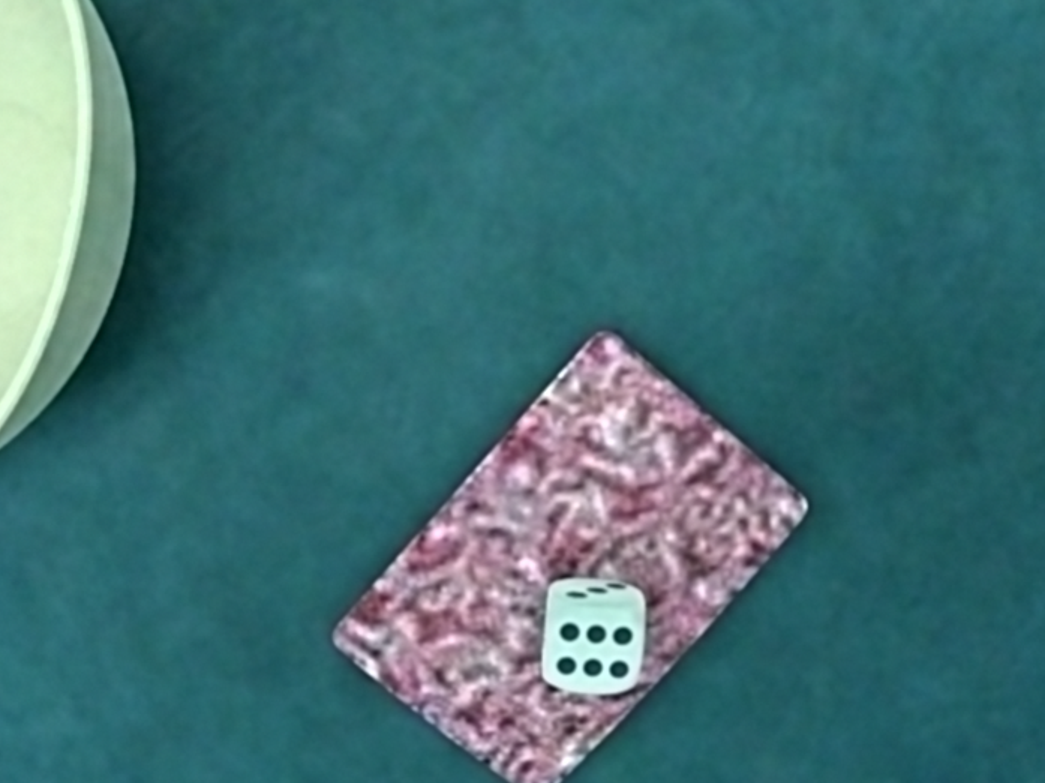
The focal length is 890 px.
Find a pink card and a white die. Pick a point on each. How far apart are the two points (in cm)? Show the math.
Pink card: pixel (624, 462), depth: about 16.8 cm
White die: pixel (582, 642), depth: about 15.0 cm
Offset in the image plane: about 3.1 cm
Depth offset = 16.8 - 15.0 = 1.8 cm
Straight-line distance = sqrt(offset in the image plane^2 + depth offset^2) = sqrt(3.1^2 + 1.8^2) = 3.6 cm
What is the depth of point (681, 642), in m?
0.168
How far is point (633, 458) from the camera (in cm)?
16.8
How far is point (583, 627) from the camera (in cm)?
15.0
